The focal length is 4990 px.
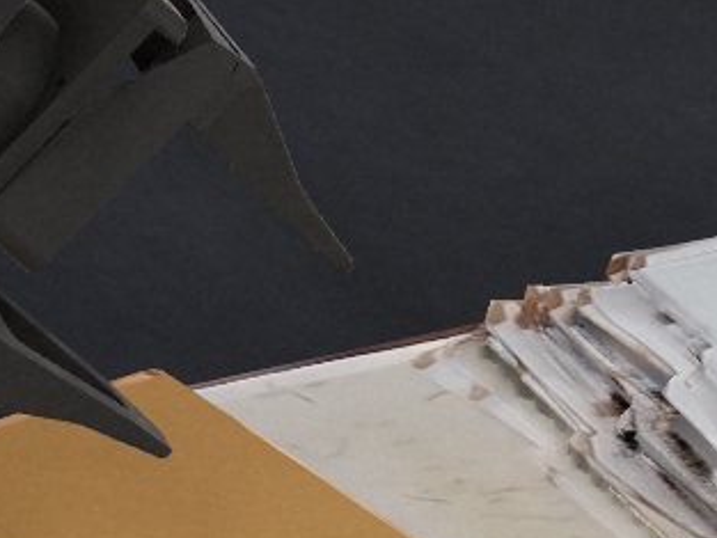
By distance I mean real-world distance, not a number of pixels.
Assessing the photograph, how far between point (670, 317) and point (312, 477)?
0.131 m

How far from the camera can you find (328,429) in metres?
1.393

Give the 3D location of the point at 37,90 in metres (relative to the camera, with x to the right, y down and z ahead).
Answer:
(-0.075, -0.042, 1.164)

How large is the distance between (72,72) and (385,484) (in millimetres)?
245

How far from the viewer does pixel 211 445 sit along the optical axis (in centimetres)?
137.0

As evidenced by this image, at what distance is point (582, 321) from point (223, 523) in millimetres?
154

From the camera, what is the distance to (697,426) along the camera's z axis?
4.465 ft

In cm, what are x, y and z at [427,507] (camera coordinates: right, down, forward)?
(1.9, 6.5, 135.8)

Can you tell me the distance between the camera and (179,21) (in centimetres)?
116.1

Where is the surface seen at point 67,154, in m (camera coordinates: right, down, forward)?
(-0.068, -0.027, 1.163)

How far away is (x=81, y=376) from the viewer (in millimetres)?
1230

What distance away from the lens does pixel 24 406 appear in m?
1.191

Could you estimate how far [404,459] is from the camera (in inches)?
54.39

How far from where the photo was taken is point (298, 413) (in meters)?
1.400

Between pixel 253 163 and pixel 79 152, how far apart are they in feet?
0.148

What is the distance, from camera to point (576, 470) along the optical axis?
1.384 metres
